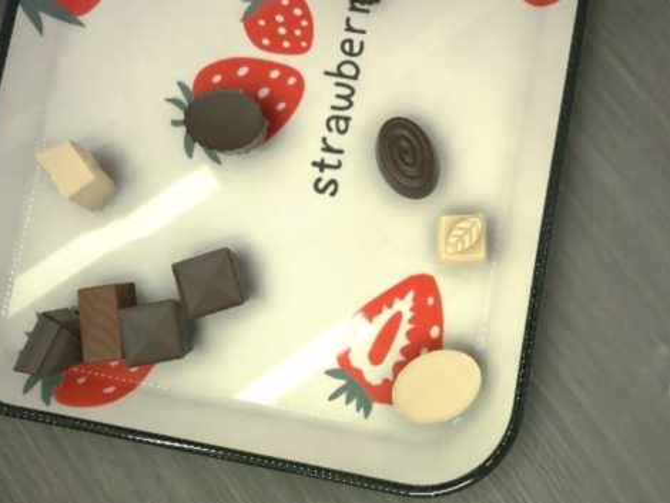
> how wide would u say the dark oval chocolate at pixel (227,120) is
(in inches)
1.4
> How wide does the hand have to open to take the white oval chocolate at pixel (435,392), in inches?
1.5
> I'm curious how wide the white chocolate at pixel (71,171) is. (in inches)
0.8
